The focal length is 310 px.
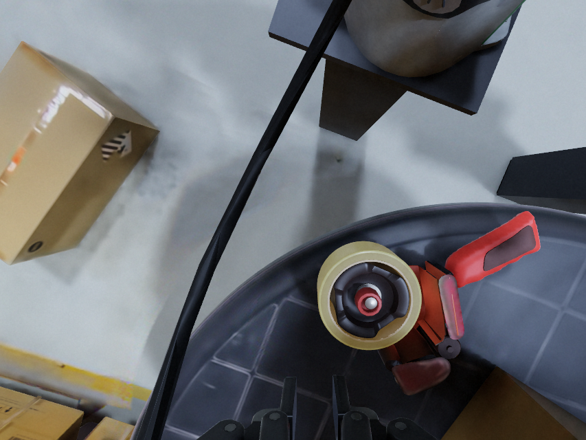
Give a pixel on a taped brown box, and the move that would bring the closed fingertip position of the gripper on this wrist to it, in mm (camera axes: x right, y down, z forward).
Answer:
[51,139], offset (-625, -304, 655)

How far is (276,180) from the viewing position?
1036 millimetres

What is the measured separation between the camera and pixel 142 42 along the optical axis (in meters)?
1.02

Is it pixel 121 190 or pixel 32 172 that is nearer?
pixel 32 172

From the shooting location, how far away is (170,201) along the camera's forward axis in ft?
3.50

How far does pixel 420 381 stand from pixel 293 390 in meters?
0.19

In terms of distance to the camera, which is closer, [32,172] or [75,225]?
[32,172]

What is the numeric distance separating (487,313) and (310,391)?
224mm

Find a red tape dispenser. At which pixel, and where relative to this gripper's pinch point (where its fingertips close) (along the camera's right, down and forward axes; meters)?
(413, 379), offset (0.102, 0.052, 0.109)

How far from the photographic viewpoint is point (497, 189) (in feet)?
3.25

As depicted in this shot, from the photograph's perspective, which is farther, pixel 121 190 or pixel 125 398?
pixel 125 398

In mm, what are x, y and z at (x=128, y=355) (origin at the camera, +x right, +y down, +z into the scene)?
(-574, 477, 1139)

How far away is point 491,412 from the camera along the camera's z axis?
12.71 inches

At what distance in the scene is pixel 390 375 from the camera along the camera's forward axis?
1.183 feet

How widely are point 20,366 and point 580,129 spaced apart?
2.06 m

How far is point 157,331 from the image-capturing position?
112.2 cm

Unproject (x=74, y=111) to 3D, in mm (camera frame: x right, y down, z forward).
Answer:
(-548, -273, 827)

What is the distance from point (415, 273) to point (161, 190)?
36.81 inches

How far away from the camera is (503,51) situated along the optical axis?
0.94 m
